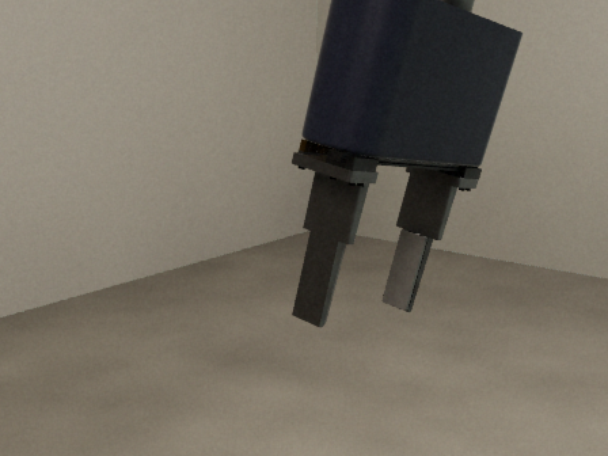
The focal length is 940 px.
Looking through the camera, the spot at pixel [481, 320] is about 2.36 meters away.
The spot at pixel [2, 242] has a depth from the camera of 2.37 meters.
By my estimate, the spot at pixel [16, 34] is 2.32 meters from the camera.
In camera coordinates, the spot at pixel [337, 63] has a depth of 0.47 meters.
